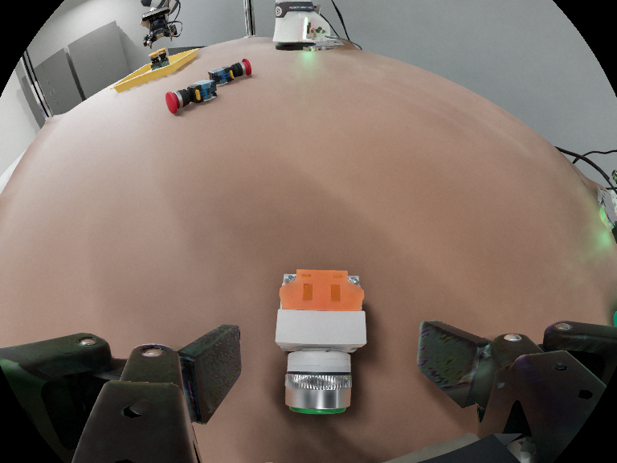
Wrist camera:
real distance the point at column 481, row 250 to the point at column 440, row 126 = 20 centimeters
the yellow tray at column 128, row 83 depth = 47 centimeters
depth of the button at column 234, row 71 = 35 centimeters
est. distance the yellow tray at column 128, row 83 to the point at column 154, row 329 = 80 centimeters
